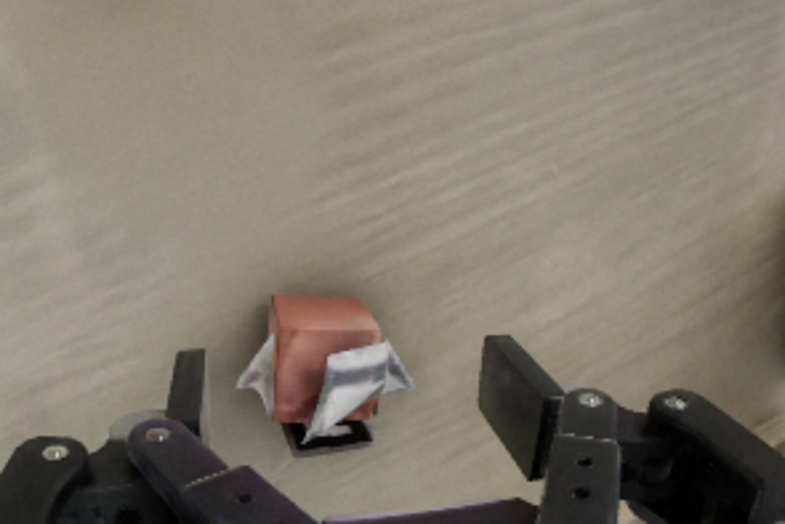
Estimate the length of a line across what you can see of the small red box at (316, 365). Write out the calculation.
Real span ≈ 5.0 cm
Endpoints: (269, 310), (380, 441)
Span in the image = √((380 − 269)² + (441 − 310)²) = 172 px
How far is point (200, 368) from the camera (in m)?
0.143
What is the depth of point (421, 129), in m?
0.192
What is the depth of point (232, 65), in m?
0.180
